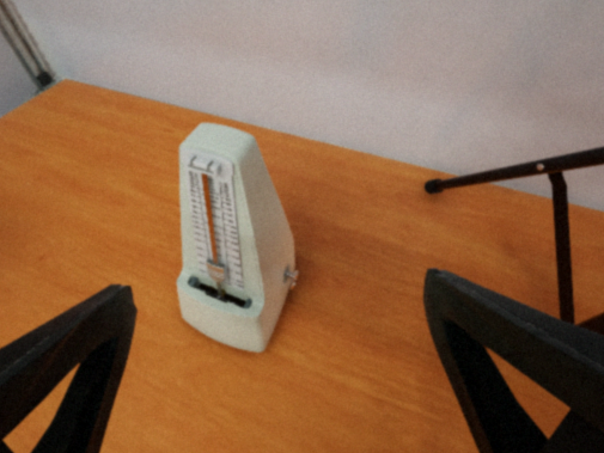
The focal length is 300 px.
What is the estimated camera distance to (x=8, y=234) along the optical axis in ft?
1.107

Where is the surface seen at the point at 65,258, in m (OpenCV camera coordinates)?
(-0.274, 0.036, 0.326)

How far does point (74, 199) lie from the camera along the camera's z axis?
0.376 meters

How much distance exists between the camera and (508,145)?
1.322 ft

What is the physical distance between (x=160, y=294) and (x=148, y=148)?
0.819ft

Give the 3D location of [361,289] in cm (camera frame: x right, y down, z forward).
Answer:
(6.0, 6.5, 33.5)

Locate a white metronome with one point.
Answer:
(220, 291)

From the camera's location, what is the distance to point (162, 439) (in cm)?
24.6

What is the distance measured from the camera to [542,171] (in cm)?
27.2

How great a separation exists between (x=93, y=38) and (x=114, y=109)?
0.122m

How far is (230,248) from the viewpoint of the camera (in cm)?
21.1

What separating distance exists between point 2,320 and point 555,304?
0.558 m

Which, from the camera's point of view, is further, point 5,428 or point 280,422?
point 280,422

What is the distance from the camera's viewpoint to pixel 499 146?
1.337ft

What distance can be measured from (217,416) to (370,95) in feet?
1.305

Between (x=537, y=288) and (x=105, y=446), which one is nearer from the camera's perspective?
(x=105, y=446)

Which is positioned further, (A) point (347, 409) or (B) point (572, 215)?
(B) point (572, 215)

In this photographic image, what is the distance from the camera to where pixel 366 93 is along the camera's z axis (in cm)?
40.4
